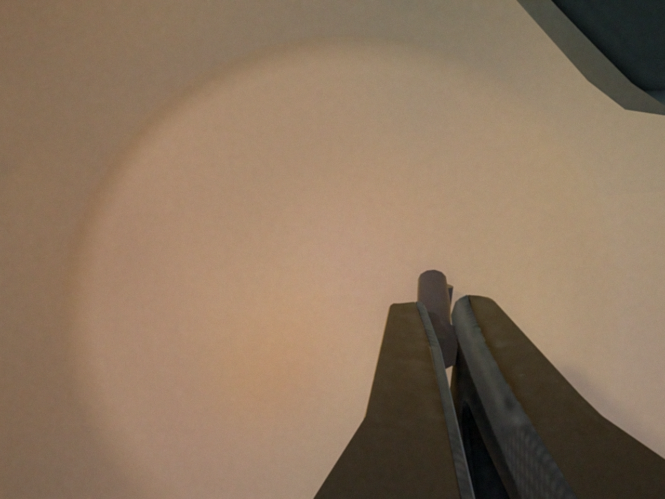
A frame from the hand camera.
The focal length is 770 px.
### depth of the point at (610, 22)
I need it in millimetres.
20

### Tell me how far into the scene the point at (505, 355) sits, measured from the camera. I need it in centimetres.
9.0

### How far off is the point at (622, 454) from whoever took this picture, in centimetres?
6.9

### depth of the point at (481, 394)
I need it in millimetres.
90

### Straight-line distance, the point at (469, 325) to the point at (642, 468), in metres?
0.034

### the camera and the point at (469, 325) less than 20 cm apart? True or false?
True

